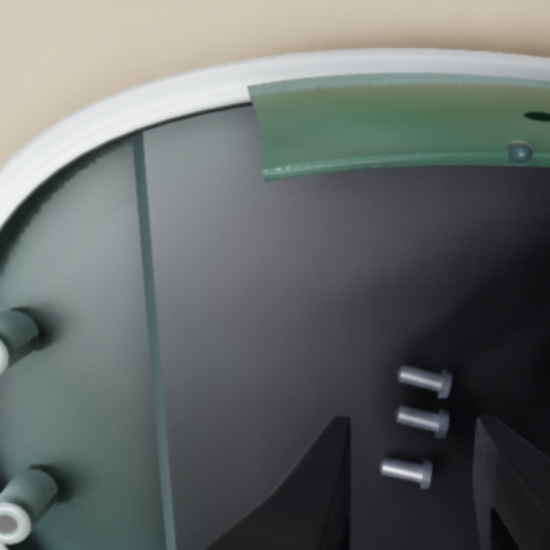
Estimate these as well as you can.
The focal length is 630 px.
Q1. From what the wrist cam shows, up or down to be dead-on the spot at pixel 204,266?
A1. Up.

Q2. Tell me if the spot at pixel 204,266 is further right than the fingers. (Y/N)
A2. N.

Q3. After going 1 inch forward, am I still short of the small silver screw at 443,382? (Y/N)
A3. N.

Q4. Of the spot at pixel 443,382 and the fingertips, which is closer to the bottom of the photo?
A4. The fingertips.

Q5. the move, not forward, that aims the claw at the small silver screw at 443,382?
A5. 0.3 inches right, 0.1 inches up.

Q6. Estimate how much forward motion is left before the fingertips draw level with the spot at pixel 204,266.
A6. About 0.8 inches.

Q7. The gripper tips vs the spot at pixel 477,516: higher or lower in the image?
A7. Higher.

